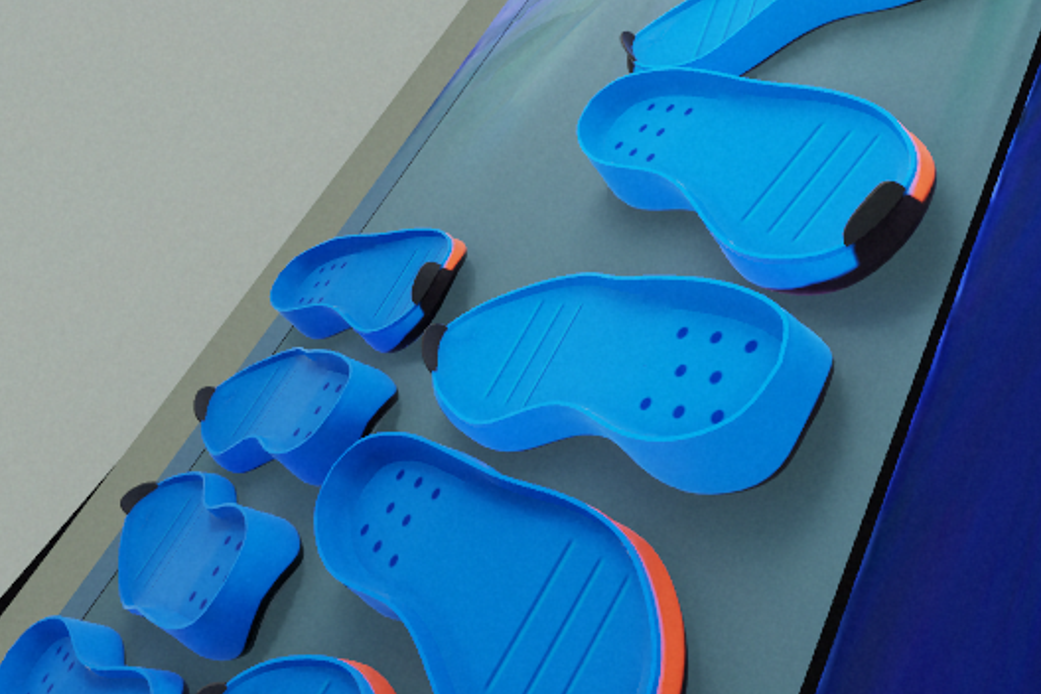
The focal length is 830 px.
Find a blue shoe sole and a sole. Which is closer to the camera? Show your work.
Blue shoe sole: at (852, 180), depth ≈ 33.5 cm
Sole: at (570, 663), depth ≈ 27.8 cm
Depths: 27.8 < 33.5
Answer: sole
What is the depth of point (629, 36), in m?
0.528
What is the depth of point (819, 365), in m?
0.277
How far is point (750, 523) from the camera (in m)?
0.285
